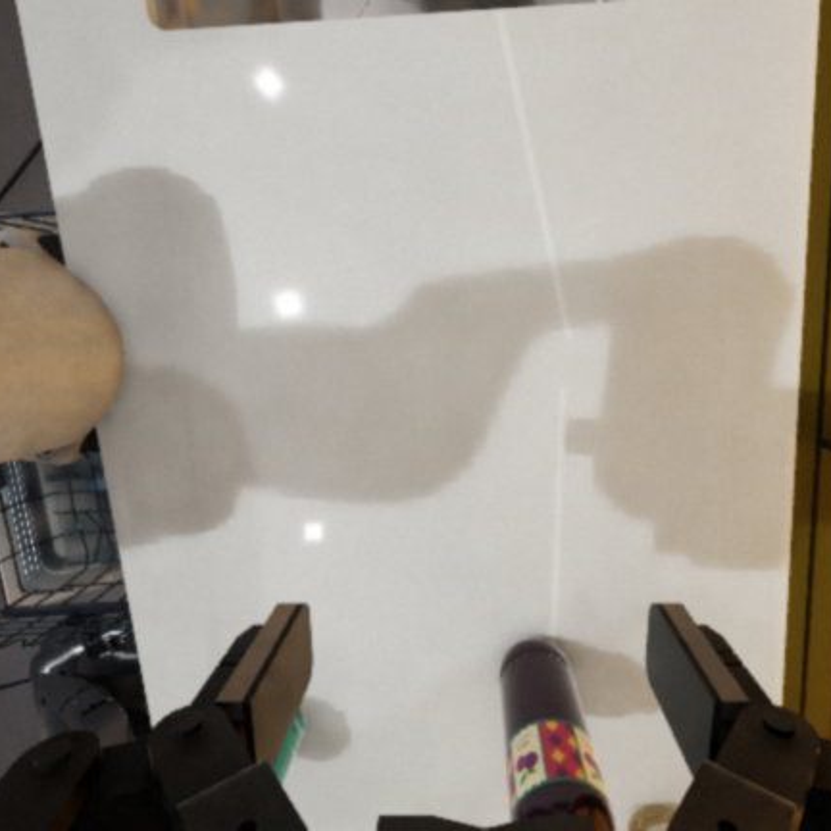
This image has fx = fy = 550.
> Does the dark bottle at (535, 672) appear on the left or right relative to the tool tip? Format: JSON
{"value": "right"}
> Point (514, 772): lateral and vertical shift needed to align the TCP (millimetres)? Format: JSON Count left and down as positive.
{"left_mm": -26, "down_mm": 213}
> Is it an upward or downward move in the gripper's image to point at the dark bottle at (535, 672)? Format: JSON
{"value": "down"}
